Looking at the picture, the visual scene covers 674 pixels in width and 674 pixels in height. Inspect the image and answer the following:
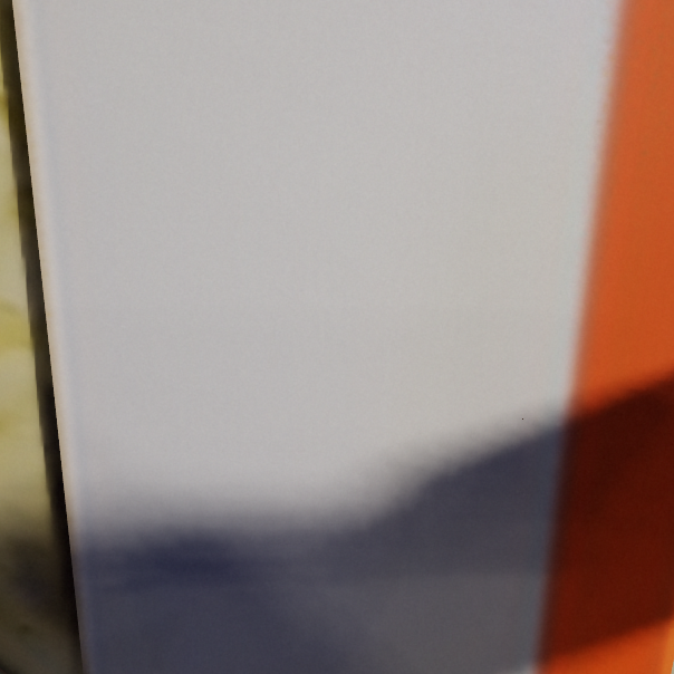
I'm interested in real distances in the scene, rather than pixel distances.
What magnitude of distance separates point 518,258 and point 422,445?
0.061 ft

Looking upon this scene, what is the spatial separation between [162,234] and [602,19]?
38mm

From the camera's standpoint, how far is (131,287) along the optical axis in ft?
0.256

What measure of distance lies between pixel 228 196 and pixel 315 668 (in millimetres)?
47

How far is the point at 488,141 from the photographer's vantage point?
0.241 ft

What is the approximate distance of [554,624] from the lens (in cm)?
8.8

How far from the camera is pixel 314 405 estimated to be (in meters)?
0.081

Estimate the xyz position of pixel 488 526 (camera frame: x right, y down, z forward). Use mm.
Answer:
(14, 18, 84)

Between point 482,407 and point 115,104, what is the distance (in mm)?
39

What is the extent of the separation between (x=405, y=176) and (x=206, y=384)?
0.025m

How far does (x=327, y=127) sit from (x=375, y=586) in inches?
1.67

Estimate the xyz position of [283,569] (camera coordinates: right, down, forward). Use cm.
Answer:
(-0.5, 2.2, 8.7)

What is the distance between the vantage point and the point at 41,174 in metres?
0.075

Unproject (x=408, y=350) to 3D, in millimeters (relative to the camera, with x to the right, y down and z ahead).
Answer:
(6, 1, 79)

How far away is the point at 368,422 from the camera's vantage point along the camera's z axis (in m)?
0.081

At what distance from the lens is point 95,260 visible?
0.078 metres

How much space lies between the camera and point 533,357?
0.079 meters

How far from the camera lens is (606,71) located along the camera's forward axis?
7.2cm
